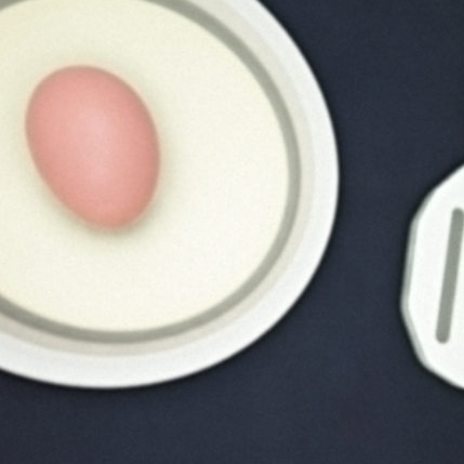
width of the egg in scene = 2.9 cm.
the egg camera distance = 9.4 cm.
